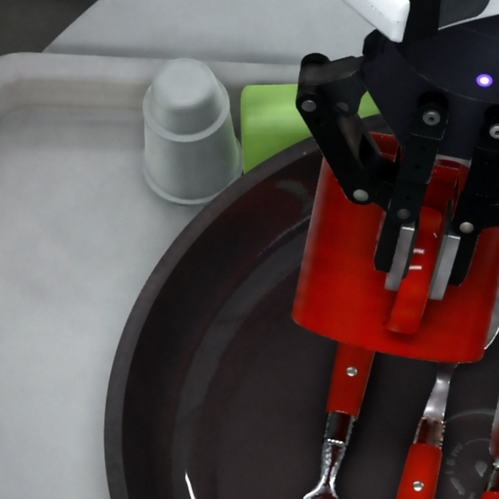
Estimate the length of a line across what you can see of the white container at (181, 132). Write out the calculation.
Real size ~ 4.0 cm
Endpoints: (144, 132), (234, 132)
Size in the image = 234 - 144 = 90 px
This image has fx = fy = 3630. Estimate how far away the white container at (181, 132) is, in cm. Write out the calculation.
Distance from the camera = focal length * real size / size in the image = 3630 * 4.0 / 90 = 161.3 cm
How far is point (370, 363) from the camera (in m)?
1.59
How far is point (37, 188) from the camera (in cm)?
164.9
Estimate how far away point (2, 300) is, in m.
1.62
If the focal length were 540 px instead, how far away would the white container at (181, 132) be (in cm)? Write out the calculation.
Distance from the camera = focal length * real size / size in the image = 540 * 4.0 / 90 = 24.0 cm
